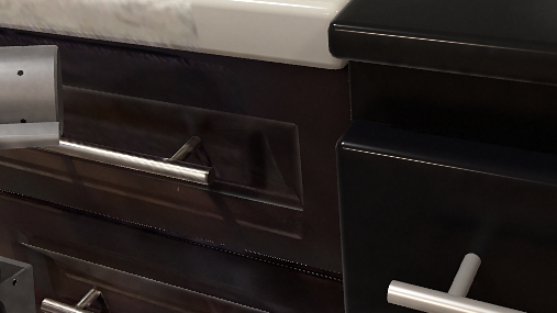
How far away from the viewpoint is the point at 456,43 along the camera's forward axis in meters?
0.467

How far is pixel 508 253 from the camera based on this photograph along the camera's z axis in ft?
1.665

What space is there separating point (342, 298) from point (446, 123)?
18.9 cm

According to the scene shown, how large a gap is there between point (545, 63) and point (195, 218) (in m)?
0.312

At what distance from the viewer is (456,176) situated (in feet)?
1.626

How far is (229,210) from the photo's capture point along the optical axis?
0.665 meters

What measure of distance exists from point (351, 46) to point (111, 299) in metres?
0.398

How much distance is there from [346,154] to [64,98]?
26.8 centimetres

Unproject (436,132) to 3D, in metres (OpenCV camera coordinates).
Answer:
(0.087, -0.014, 0.522)

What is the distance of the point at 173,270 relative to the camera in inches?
28.63

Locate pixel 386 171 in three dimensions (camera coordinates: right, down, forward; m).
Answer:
(0.058, 0.008, 0.513)

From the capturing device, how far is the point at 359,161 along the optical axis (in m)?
0.517

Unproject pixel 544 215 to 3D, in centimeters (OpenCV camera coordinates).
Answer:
(13.3, 2.9, 48.6)

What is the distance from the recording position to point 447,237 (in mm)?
519

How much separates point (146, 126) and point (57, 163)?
99 millimetres

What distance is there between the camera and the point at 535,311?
1.707 ft

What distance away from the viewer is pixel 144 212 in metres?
0.706

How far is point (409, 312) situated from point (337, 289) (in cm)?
10.6
